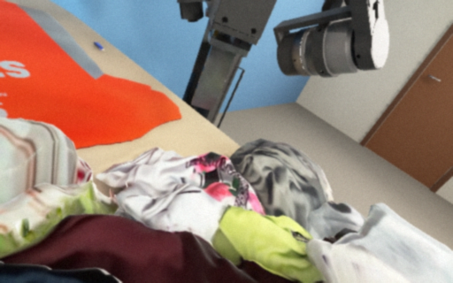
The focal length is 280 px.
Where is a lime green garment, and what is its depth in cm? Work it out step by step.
Location: (240, 240)
Edge pixels: (267, 268), (282, 215)
Size in pixels = √((282 − 267)² + (268 − 215)²) = 55 px
True size ≈ 5.5 cm
Distance = focal length × true size ÷ size in pixels = 280 × 5.5 ÷ 55 = 28.0 cm
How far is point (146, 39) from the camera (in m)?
1.478
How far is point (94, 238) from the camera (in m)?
0.185
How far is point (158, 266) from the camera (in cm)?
19.5
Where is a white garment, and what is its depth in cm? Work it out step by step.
Location: (158, 190)
Edge pixels: (101, 172), (261, 206)
Size in pixels = √((261 − 101)² + (206 − 172)²) = 164 px
True size ≈ 19.4 cm
Distance = focal length × true size ÷ size in pixels = 280 × 19.4 ÷ 164 = 33.1 cm
